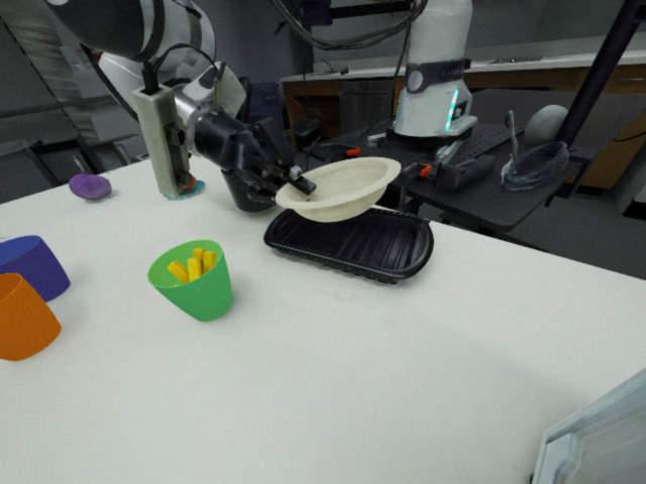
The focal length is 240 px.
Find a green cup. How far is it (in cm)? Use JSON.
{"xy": [207, 292], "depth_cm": 25.7}
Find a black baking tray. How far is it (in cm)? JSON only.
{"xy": [399, 246], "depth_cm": 36.9}
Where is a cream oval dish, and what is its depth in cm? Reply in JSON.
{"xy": [341, 182], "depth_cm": 36.1}
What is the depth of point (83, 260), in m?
0.419
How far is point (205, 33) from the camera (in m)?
0.325
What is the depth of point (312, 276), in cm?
33.8
